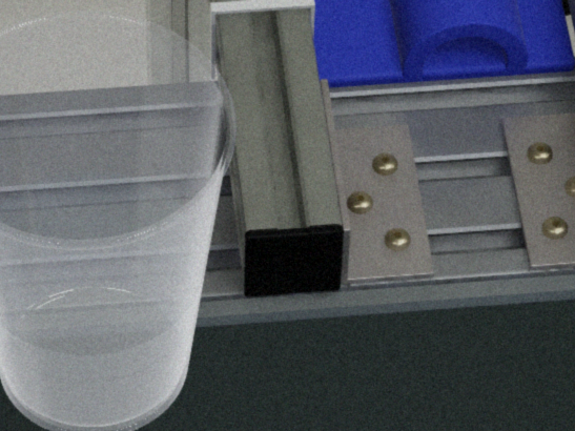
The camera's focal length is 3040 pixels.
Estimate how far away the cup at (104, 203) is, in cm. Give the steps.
True size: about 12.6 cm
Edge pixels: (43, 13), (170, 405)
Size in the image = sqrt((170 - 43)^2 + (405 - 13)^2) = 412 px
Distance from the camera = focal length * true size / size in the image = 3040 * 12.6 / 412 = 93.0 cm
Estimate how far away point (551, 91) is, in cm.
101.3
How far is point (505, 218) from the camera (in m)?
0.973
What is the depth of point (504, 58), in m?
1.007
